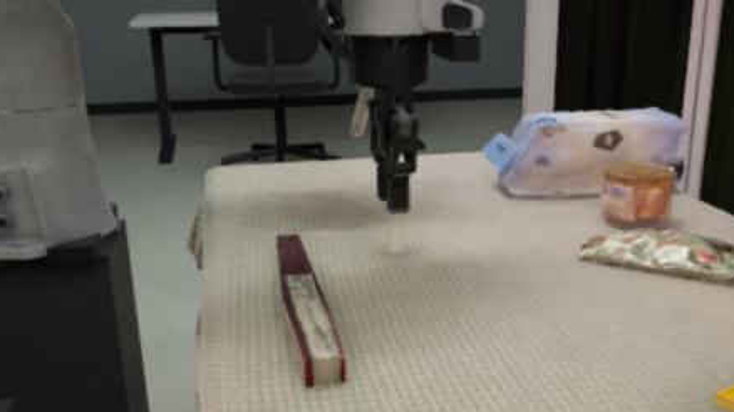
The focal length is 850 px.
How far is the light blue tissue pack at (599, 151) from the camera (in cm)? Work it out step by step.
Physical size ≈ 25.3 cm
Edge pixels: (486, 157), (681, 148)
Size in pixels = √((681 - 486)² + (157 - 148)²) = 195 px
Distance from the camera = focal length × physical size / size in pixels = 850 × 25.3 / 195 = 110.3 cm
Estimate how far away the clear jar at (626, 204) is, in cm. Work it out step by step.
Physical size ≈ 7.8 cm
Edge pixels: (601, 203), (671, 206)
Size in pixels = √((671 - 601)² + (206 - 203)²) = 70 px
Distance from the camera = focal length × physical size / size in pixels = 850 × 7.8 / 70 = 94.7 cm
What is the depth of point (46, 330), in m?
0.909
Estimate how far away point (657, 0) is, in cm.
152.9
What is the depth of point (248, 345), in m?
0.681
